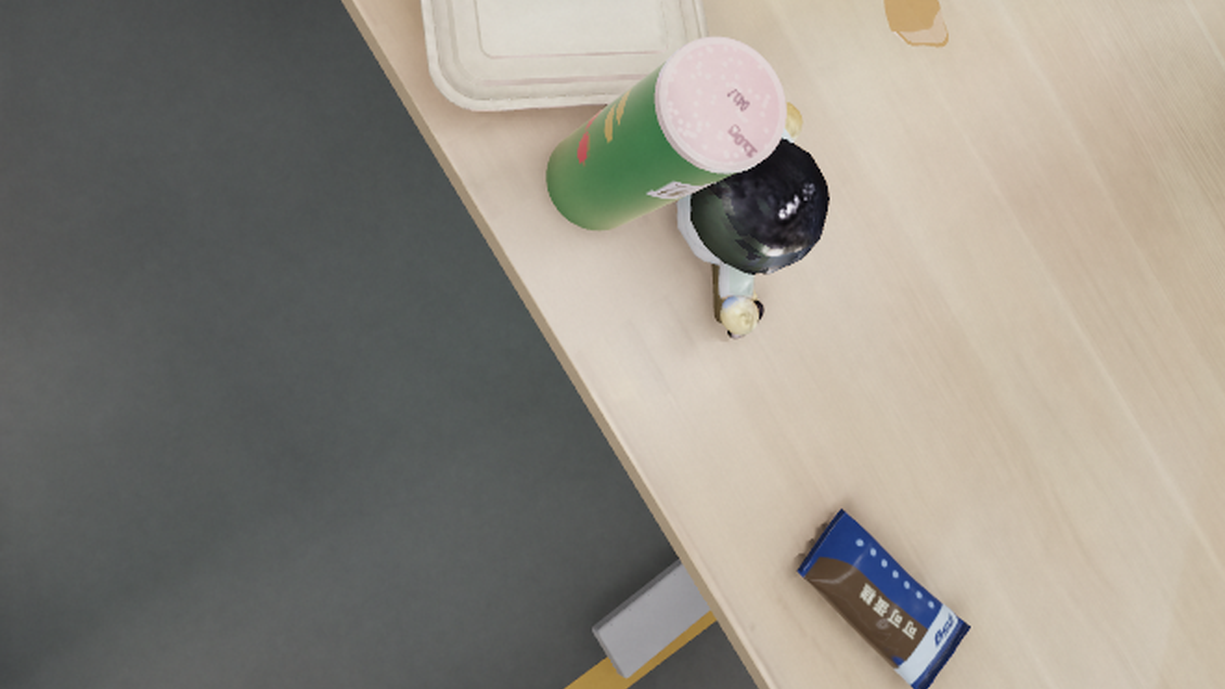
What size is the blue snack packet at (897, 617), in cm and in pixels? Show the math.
Physical span ~ 11.7 cm
Edges: (816, 542), (946, 662)
Apparent span = sqrt((946 - 816)**2 + (662 - 542)**2) = 177 px
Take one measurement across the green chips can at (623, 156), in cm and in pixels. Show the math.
Physical span ~ 6.5 cm
Edges: (597, 113), (656, 209)
Apparent span = sqrt((656 - 597)**2 + (209 - 113)**2) = 113 px
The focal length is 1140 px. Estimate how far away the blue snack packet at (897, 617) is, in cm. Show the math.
Distance from the camera = focal length * physical span / apparent span = 1140 * 11.7 / 177 = 75.4 cm
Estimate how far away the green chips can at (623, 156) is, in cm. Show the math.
Distance from the camera = focal length * physical span / apparent span = 1140 * 6.5 / 113 = 65.6 cm
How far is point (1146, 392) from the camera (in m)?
0.89
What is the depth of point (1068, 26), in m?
0.94
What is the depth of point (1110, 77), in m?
0.95
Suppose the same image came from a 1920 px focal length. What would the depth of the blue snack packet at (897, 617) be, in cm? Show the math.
Distance from the camera = focal length * physical span / apparent span = 1920 * 11.7 / 177 = 126.9 cm
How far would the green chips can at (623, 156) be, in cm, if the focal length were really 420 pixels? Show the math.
Distance from the camera = focal length * physical span / apparent span = 420 * 6.5 / 113 = 24.2 cm
